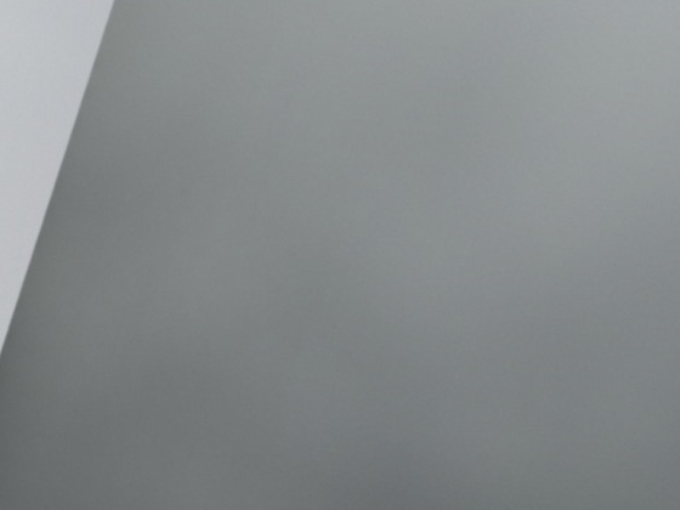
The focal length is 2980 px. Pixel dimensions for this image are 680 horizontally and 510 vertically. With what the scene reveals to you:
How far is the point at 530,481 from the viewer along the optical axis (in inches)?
144.29

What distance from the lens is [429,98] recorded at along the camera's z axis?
11.513 ft

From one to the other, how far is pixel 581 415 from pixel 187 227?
0.532 metres

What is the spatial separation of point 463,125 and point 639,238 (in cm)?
25.3

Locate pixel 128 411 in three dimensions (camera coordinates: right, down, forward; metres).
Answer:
(-0.259, 0.191, 3.652)

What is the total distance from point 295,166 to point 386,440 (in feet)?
1.201

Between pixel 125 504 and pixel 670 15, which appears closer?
pixel 670 15

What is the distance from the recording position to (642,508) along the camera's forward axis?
3.672 m

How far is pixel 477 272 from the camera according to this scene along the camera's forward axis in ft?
11.739

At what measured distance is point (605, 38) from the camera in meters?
3.478

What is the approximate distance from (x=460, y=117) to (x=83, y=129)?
0.447m

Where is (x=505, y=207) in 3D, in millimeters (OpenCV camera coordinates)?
(197, -57, 3550)

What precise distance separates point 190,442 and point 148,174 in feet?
1.140

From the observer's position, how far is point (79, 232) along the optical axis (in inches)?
140.86

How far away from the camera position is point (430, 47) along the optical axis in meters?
3.489

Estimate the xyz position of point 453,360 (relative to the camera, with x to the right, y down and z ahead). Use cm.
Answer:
(13.8, 12.7, 361.6)

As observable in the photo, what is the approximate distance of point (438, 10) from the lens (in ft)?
11.396

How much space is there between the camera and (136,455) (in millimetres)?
3671

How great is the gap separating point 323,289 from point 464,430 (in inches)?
9.82
